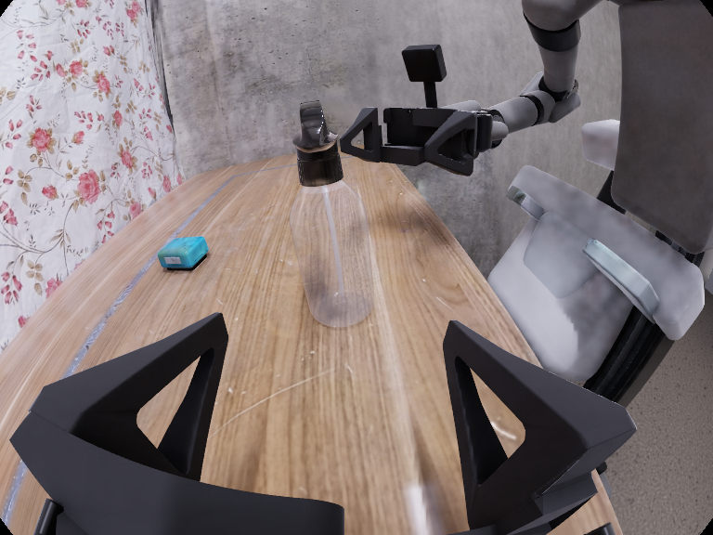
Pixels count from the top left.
Input: What would you say the width of the clear dispenser bottle is?
a) 2.2 inches
b) 1.4 inches
Output: a
